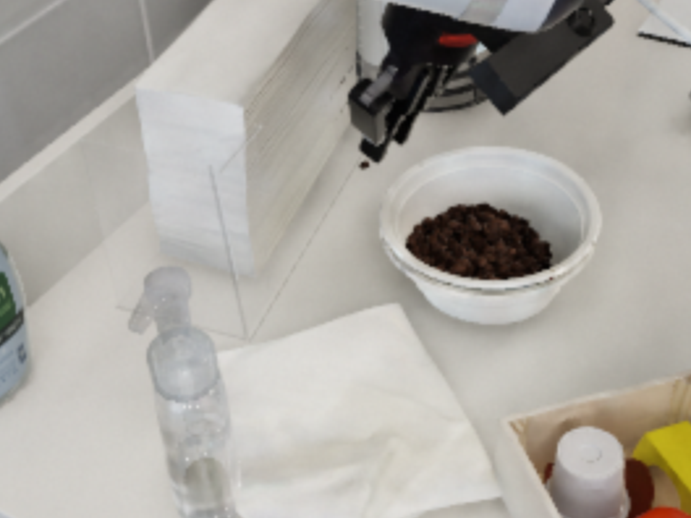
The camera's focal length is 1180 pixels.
The spot at pixel (14, 87) further away than the spot at pixel (587, 514)?
yes
what depth is the spot at pixel (166, 498) at
74.7 centimetres or so.
Which one is more in the foreground, the white napkin seen at (372, 412) or the spot at pixel (645, 262)?
The nearer one is the white napkin seen at (372, 412).
Distance to the spot at pixel (681, 142) exceeds distance to the spot at pixel (328, 351) by how much?
The spot at pixel (681, 142) is 19.1 centimetres farther back.
How far apart, point to point, are the white napkin seen at (372, 412) and the spot at pixel (166, 498)?
About 14.4 centimetres, straight-line.
